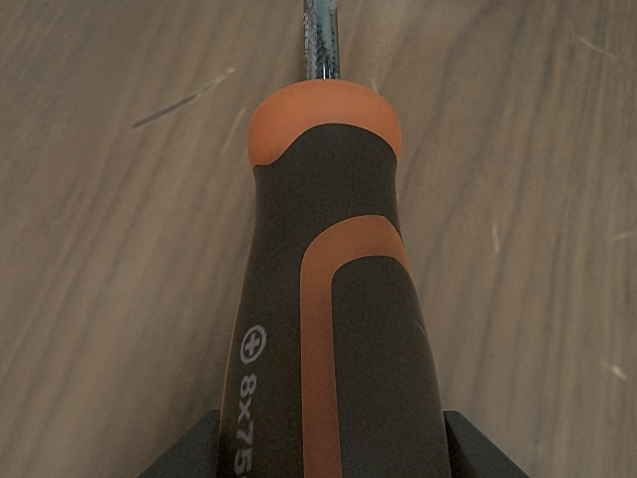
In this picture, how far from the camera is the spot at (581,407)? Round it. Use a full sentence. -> The distance between the lens and the spot at (581,407) is 0.16 m.
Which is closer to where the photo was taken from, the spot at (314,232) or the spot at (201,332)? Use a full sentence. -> Of the two, the spot at (314,232) and the spot at (201,332), the one nearest the camera is the spot at (314,232).
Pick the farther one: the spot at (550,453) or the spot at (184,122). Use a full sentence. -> Of the spot at (550,453) and the spot at (184,122), the one sitting further away is the spot at (184,122).
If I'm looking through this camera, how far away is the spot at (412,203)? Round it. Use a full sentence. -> The range from the camera to the spot at (412,203) is 0.19 m.
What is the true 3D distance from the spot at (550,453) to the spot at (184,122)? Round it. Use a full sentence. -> As the crow flies, the spot at (550,453) to the spot at (184,122) is 0.14 m.
